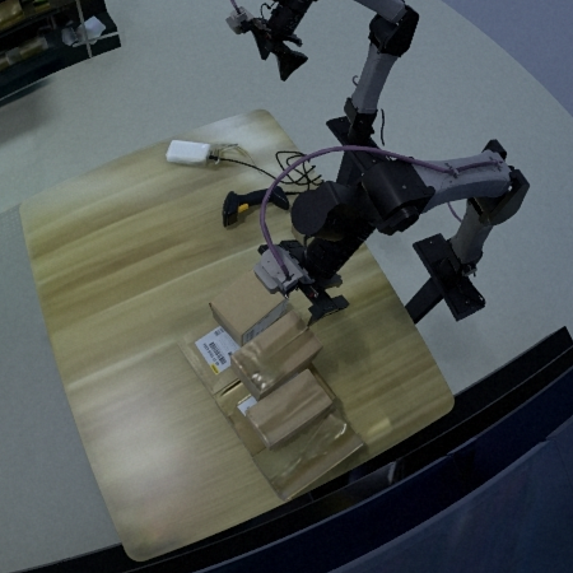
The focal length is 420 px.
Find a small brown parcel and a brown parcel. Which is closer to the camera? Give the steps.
Small brown parcel: at (292, 410), depth ≈ 69.4 cm
Brown parcel: at (213, 367), depth ≈ 78.5 cm
Comparison: 69.4 < 78.5
Answer: small brown parcel
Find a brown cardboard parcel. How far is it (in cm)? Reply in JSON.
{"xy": [296, 346], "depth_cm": 69.9}
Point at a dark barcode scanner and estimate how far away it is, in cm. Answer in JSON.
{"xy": [234, 201], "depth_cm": 96.5}
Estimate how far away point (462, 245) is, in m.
0.738
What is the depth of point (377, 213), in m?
0.510
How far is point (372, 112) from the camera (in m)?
0.926
